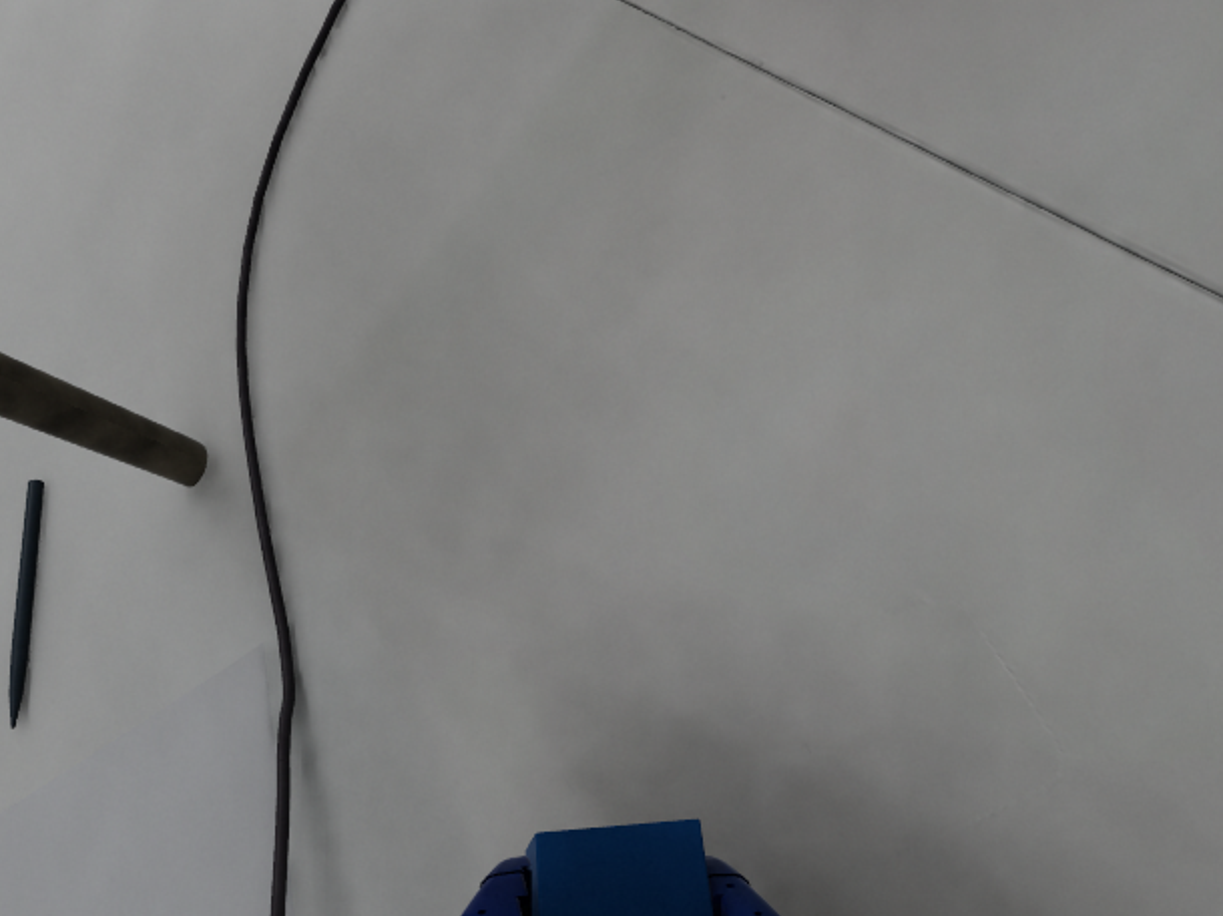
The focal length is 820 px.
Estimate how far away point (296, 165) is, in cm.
41.8
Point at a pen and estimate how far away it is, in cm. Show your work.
Pixel: (17, 685)
Edge pixels: (12, 729), (37, 480)
Apparent size = sqrt((37 - 12)**2 + (729 - 480)**2) = 250 px
Physical size ~ 13.9 cm
Distance = focal length * physical size / apparent size = 820 * 13.9 / 250 = 45.6 cm
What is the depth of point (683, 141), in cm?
28.0
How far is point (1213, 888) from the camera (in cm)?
15.7
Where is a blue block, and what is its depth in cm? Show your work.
Pixel: (581, 890)
Edge pixels: (532, 908), (710, 891)
Apparent size = sqrt((710 - 532)**2 + (908 - 891)**2) = 179 px
Physical size ~ 3.3 cm
Distance = focal length * physical size / apparent size = 820 * 3.3 / 179 = 15.1 cm
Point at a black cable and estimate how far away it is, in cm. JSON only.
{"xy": [276, 894], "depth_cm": 26.0}
